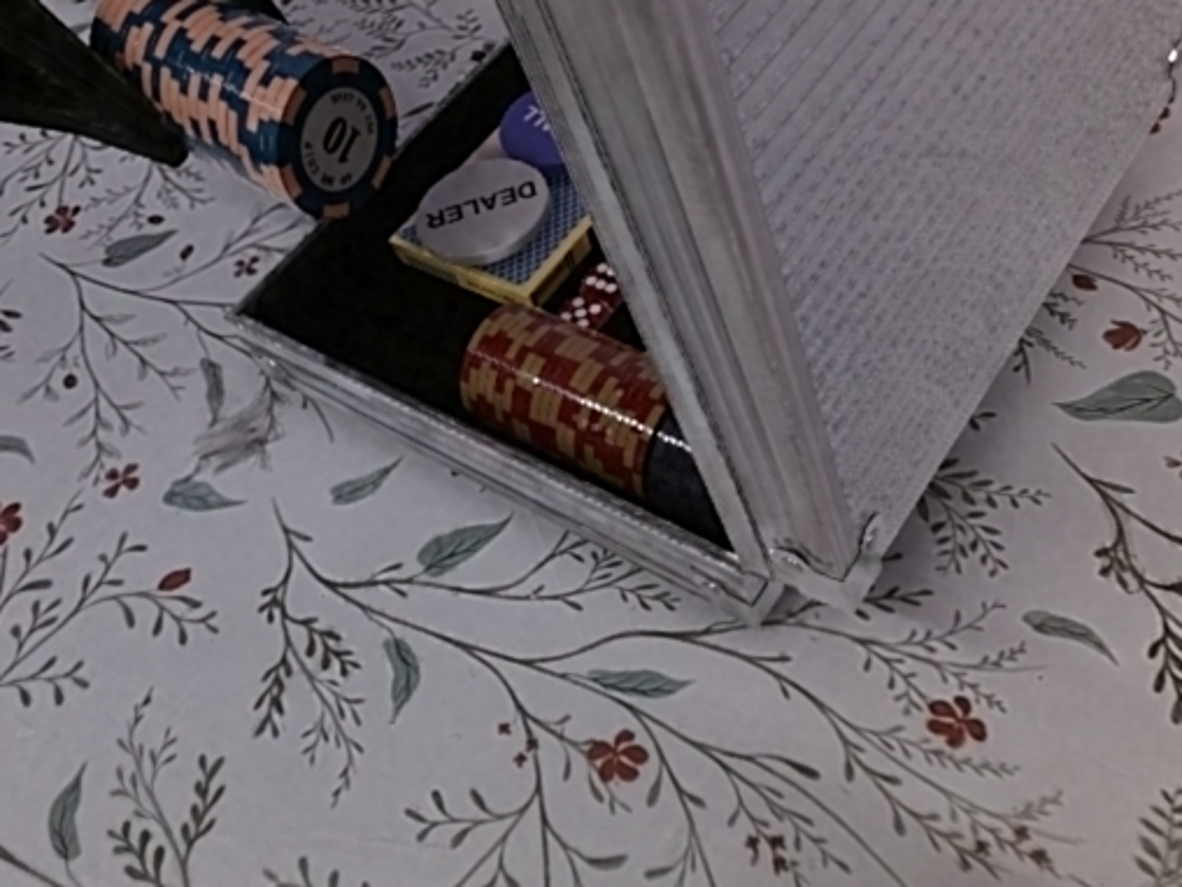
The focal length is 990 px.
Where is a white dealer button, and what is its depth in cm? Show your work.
Pixel: (475, 233)
Edges: (416, 234), (549, 190)
Size in the image = √((549 - 416)² + (234 - 190)²) = 140 px
Physical size ≈ 4.8 cm
Depth = focal length · physical size / size in the image = 990 · 4.8 / 140 = 33.9 cm
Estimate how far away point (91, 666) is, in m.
0.314
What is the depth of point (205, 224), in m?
0.416
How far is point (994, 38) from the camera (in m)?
0.194
